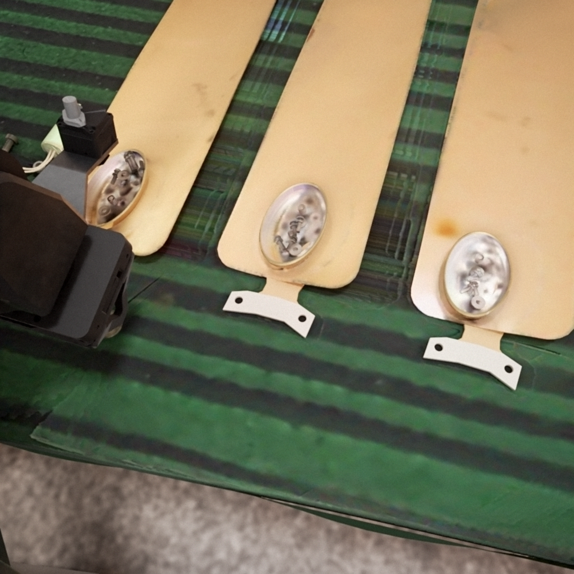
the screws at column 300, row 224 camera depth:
46 cm
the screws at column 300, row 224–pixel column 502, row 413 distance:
22 cm
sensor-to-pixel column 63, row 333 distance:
29 cm
